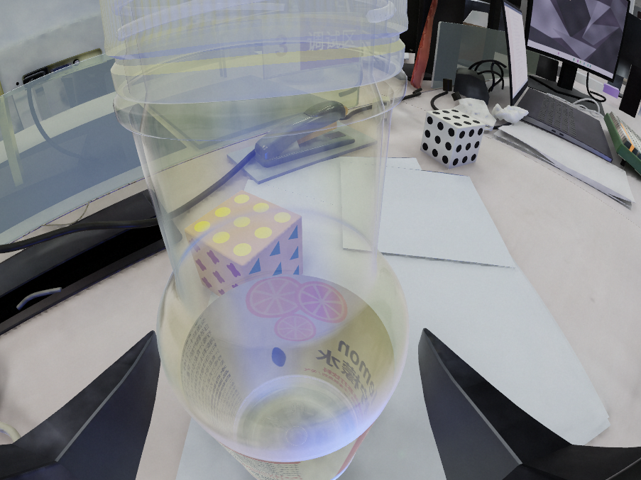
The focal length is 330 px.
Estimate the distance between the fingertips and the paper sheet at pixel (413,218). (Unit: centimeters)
23.8 centimetres.
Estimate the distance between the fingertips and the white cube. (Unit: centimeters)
35.8 centimetres.
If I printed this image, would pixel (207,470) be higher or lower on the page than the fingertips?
Lower.
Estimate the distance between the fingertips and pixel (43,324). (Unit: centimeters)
24.7 centimetres.
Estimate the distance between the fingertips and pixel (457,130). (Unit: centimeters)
35.0 centimetres.
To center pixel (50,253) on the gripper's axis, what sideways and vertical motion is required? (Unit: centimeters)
24.0 centimetres left; 5.9 centimetres down.
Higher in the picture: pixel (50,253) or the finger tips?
Pixel (50,253).
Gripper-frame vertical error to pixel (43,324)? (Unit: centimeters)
8.9 centimetres down.
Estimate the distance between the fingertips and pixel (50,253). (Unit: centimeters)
28.8 centimetres.
